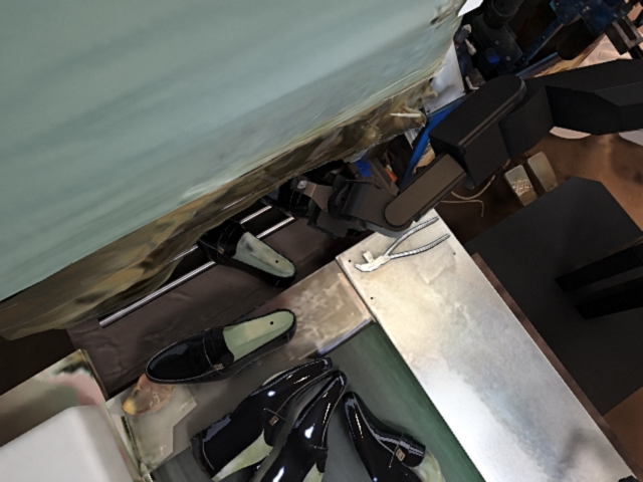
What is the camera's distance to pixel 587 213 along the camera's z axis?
4.867 feet

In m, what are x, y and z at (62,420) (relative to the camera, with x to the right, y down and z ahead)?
(-0.399, 0.276, 0.723)

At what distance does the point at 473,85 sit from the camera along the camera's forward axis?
3.958ft

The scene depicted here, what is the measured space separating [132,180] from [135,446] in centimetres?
52.7

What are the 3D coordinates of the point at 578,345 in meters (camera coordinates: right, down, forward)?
(0.745, 0.305, 1.361)

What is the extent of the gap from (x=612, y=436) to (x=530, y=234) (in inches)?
29.24

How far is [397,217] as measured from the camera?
2.438ft

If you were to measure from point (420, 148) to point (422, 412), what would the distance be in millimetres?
708

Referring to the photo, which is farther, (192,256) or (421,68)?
(192,256)

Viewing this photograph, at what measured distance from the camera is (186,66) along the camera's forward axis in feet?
1.31

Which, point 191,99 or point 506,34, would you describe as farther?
point 506,34

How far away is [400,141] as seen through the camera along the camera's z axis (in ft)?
4.33

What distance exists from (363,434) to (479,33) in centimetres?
105.8

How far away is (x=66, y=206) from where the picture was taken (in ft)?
1.57

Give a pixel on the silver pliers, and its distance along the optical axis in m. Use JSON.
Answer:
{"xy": [374, 265], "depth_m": 0.876}

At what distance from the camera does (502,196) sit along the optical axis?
69.35 inches

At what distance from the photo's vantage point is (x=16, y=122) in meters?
0.35

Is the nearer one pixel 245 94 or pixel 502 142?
pixel 245 94

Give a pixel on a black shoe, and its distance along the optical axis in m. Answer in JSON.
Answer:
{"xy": [241, 338], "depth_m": 0.769}
